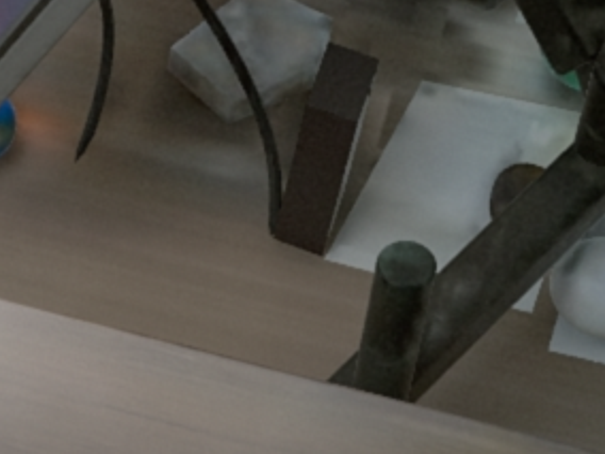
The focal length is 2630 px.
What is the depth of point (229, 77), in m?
1.827
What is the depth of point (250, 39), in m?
1.851
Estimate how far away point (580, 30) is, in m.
1.601
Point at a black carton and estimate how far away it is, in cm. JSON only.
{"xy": [316, 150], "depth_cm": 169.8}
